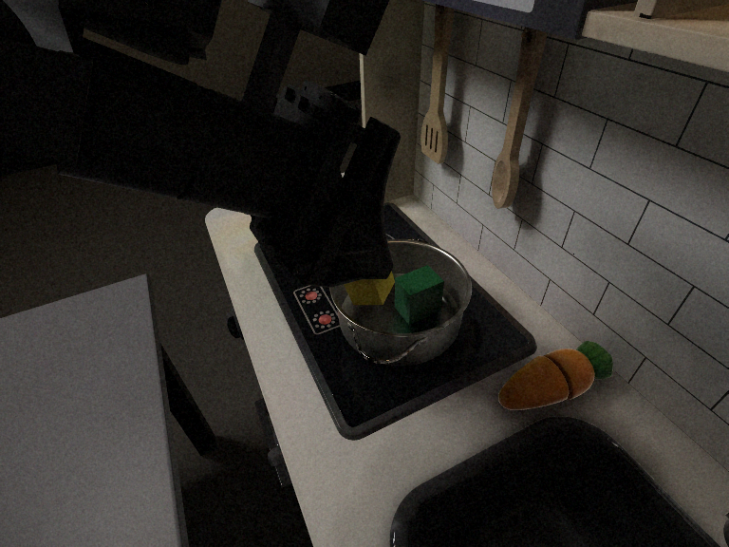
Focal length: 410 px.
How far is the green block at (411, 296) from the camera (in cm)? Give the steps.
Actual size ≈ 5.3 cm
Edge pixels: (394, 304), (444, 282)
Size in pixels = √((444 - 394)² + (304 - 282)²) = 55 px
Distance from the camera = focal length × actual size / size in pixels = 410 × 5.3 / 55 = 39.5 cm
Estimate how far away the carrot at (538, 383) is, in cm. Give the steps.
Actual size ≈ 5.0 cm
Edge pixels: (500, 403), (561, 372)
Size in pixels = √((561 - 500)² + (403 - 372)²) = 68 px
Distance from the camera = focal length × actual size / size in pixels = 410 × 5.0 / 68 = 30.1 cm
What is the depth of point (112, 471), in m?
0.417
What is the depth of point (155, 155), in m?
0.176
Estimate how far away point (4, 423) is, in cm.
46.3
